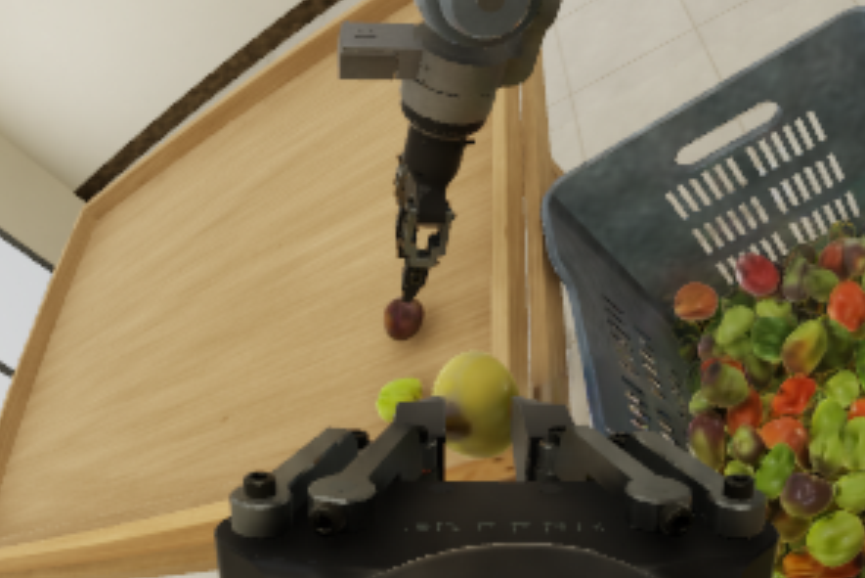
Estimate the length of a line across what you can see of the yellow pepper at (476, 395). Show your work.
Physical span ≈ 3.1 cm
Edge pixels: (476, 352), (476, 456)
Span in the image = 456 - 352 = 104 px
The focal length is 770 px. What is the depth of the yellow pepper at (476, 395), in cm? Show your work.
Depth = focal length · physical span / span in the image = 770 · 3.1 / 104 = 23.0 cm
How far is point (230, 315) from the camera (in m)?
1.018
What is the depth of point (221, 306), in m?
1.048
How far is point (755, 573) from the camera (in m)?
0.107
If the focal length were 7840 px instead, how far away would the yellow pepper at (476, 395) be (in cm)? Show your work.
Depth = focal length · physical span / span in the image = 7840 · 3.1 / 104 = 233.7 cm
